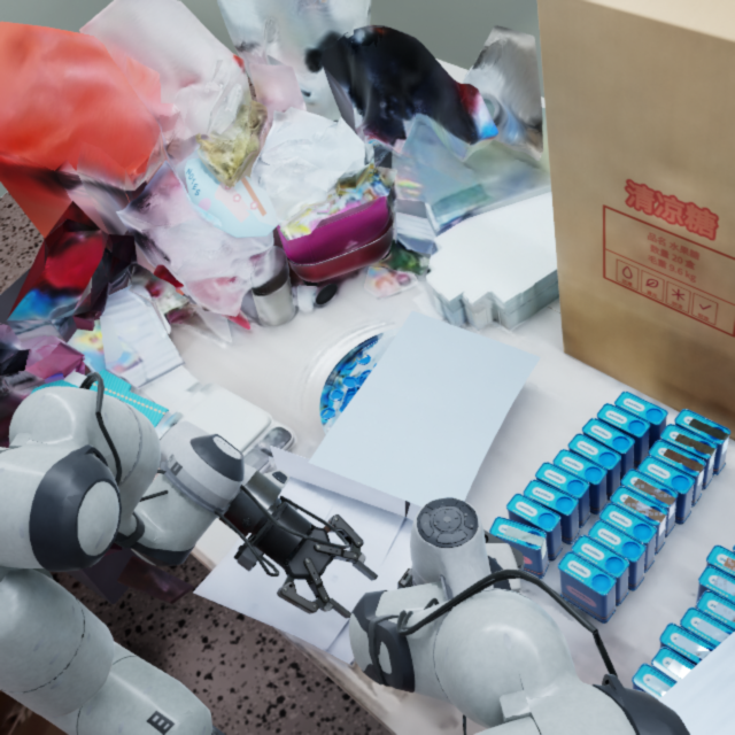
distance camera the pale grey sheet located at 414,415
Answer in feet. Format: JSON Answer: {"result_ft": 5.4}
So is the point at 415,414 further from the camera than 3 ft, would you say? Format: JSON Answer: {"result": true}
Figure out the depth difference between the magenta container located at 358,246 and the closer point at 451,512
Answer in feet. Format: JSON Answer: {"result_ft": 2.7}
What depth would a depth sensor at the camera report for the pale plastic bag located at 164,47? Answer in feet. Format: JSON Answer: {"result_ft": 6.5}
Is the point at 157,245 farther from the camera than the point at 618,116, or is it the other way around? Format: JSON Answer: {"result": "point at 157,245"}
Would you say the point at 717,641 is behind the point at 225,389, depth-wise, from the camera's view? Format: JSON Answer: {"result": false}
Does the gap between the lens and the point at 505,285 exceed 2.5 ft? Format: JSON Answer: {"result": true}
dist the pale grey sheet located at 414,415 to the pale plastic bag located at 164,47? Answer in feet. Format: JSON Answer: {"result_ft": 3.1}
